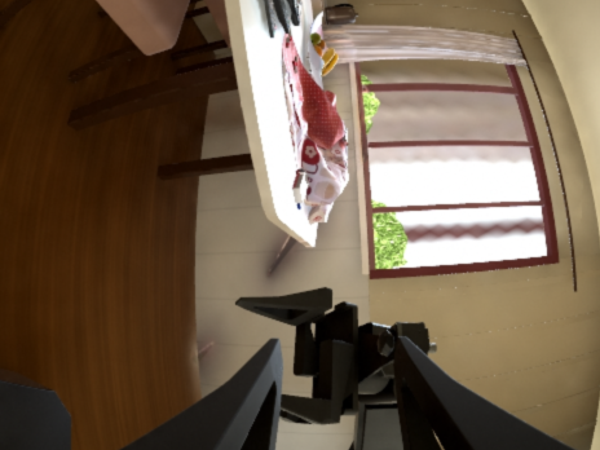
Which way, up or down in the wrist camera picture, should the jaws move so they point straight at the surface at [301, 367]?
down
Distance and direction, both horizontal and vertical, from the gripper's aim to the surface at [396, 414]? Answer in meters.
right: 0.076 meters, down: 0.260 meters
Sideways adjustment for the surface at [301, 367]? Answer in meters.
left: 0.030 meters
Does the surface at [336, 380] lie closer than 0.2 meters to the tips of the claw? Reply YES or NO.
YES
